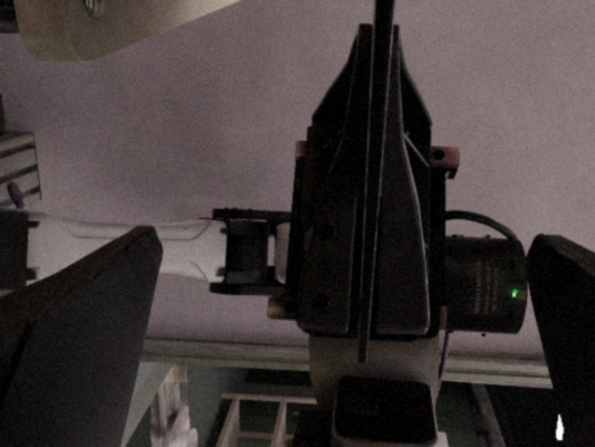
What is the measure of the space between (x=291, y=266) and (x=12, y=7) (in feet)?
0.516

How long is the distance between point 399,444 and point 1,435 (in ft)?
0.582

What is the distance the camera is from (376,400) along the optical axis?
10.84 inches

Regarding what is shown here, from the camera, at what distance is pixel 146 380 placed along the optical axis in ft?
4.450

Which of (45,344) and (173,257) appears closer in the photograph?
(45,344)

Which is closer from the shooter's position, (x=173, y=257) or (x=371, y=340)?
(x=371, y=340)

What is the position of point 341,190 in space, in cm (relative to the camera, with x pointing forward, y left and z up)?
(24.2, -1.7, 1.3)

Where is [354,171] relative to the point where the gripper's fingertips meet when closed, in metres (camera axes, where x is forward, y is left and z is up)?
(0.096, -0.010, 0.020)

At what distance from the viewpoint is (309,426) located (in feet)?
0.849

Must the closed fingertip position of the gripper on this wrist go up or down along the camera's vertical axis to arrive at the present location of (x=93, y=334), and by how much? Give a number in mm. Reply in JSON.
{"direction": "down", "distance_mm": 21}

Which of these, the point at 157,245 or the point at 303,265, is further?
the point at 303,265

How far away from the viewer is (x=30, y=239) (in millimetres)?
509

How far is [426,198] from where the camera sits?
0.897ft

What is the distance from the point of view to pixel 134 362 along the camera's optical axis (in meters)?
0.137

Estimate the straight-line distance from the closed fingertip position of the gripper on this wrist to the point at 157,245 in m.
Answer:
0.048

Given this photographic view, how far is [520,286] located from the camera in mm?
337

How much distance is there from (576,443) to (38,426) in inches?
3.91

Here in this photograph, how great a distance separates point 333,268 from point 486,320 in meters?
0.136

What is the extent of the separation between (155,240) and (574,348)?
0.096m

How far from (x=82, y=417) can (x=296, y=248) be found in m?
0.193

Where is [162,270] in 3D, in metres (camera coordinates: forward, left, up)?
(0.589, 0.129, -0.045)

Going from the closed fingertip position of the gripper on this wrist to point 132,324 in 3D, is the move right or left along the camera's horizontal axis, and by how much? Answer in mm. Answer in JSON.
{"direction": "left", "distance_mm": 48}

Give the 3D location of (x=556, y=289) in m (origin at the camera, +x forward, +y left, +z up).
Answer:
(0.128, -0.055, -0.014)

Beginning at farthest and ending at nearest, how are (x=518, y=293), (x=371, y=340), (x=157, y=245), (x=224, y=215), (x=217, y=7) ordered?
(x=224, y=215) → (x=217, y=7) → (x=518, y=293) → (x=371, y=340) → (x=157, y=245)

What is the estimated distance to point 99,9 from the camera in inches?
7.92

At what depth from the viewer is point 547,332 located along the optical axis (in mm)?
134

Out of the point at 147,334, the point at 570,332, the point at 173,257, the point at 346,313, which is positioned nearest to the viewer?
the point at 570,332
